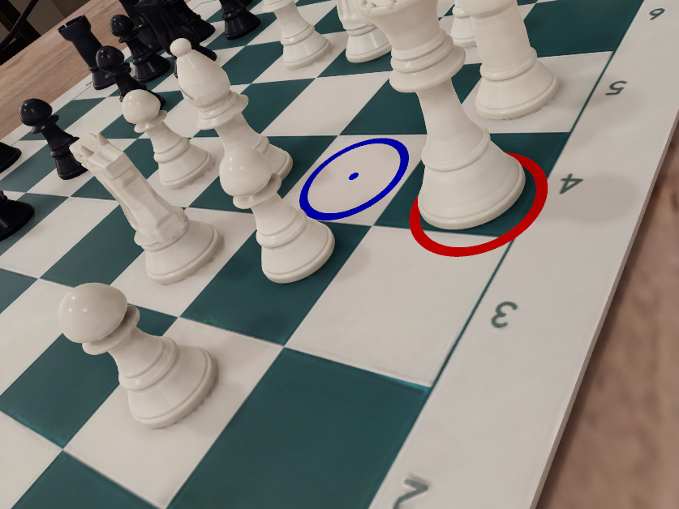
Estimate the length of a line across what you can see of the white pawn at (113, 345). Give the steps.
Physical size ≈ 3.2 cm
Opposite edges: (58, 307), (198, 404)
Size in the image = √((198 − 58)² + (404 − 307)²) = 170 px
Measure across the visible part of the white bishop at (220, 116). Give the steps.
Physical size ≈ 1.6 cm
Opposite edges: (206, 129), (245, 95)
Size in the image = √((245 − 206)² + (129 − 95)²) = 52 px
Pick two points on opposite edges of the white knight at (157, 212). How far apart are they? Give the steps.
Physical size ≈ 3.7 cm
Opposite edges: (117, 147), (195, 272)
Size in the image = √((195 − 117)² + (272 − 147)²) = 147 px
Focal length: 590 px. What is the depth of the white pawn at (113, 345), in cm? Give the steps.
Depth = focal length × physical size / size in the image = 590 × 3.2 / 170 = 11.1 cm
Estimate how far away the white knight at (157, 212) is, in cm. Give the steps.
Depth = focal length × physical size / size in the image = 590 × 3.7 / 147 = 14.9 cm
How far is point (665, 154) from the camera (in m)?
0.130
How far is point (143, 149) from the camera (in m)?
0.239
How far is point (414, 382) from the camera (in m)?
0.107
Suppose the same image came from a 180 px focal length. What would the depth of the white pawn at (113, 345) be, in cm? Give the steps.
Depth = focal length × physical size / size in the image = 180 × 3.2 / 170 = 3.4 cm
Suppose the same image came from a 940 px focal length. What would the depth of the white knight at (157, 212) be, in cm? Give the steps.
Depth = focal length × physical size / size in the image = 940 × 3.7 / 147 = 23.7 cm
